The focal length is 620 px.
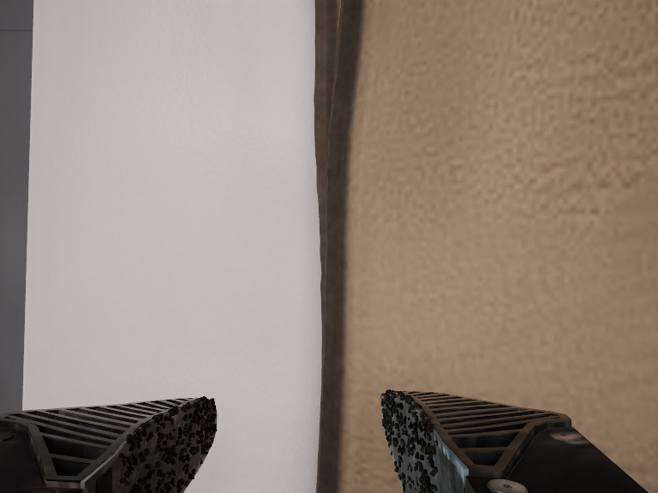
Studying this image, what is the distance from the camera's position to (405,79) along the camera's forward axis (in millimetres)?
206

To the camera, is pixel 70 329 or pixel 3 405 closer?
pixel 70 329

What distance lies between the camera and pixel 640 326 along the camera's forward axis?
0.178 meters

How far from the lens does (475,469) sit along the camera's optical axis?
0.285ft

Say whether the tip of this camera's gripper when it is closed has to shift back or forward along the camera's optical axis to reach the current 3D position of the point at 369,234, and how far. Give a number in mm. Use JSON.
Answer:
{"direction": "forward", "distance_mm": 55}

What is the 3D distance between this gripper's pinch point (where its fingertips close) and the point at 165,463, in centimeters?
4.6

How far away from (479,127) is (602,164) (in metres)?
0.038

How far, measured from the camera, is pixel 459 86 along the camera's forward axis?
0.651 ft

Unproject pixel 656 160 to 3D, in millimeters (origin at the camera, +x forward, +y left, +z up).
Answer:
(174, -92, 24)

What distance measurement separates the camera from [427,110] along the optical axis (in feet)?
0.666

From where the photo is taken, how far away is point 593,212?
18.3cm

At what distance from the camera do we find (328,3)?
221 millimetres

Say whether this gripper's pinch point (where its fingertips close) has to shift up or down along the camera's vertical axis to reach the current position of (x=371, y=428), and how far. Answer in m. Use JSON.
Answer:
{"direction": "down", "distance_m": 0.024}

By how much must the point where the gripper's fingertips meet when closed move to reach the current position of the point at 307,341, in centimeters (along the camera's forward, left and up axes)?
(8.1, 0.1, 0.3)

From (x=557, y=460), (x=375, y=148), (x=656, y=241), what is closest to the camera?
(x=557, y=460)

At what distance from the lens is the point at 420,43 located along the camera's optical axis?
0.203 metres

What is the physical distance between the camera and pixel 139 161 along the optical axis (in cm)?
27.3

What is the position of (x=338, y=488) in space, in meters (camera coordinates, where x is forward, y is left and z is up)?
(0.225, -0.004, -0.088)

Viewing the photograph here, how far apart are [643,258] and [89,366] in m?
0.240

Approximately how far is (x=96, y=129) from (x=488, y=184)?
0.597 feet

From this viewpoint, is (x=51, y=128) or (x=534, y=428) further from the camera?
(x=51, y=128)

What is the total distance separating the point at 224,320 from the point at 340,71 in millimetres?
111

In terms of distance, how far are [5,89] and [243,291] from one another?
1.521 metres

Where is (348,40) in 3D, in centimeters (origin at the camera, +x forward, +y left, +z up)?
(21.5, -0.7, 7.1)

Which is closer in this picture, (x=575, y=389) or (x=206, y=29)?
(x=575, y=389)

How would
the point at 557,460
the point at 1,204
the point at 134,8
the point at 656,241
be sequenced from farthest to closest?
the point at 1,204
the point at 134,8
the point at 656,241
the point at 557,460

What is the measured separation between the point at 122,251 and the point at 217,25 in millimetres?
108
